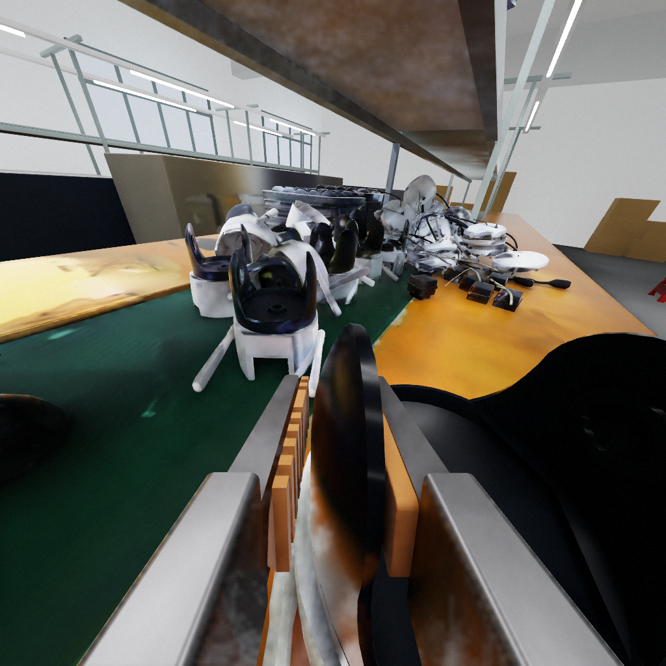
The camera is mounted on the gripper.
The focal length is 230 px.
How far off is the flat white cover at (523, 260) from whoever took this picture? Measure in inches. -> Roughly 24.5 inches.
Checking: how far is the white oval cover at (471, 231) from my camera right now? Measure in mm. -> Roughly 662 millimetres.
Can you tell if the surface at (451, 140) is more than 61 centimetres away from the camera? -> Yes.
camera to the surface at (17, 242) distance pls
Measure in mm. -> Roughly 968 millimetres.
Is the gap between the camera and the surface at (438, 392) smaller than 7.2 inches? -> Yes.
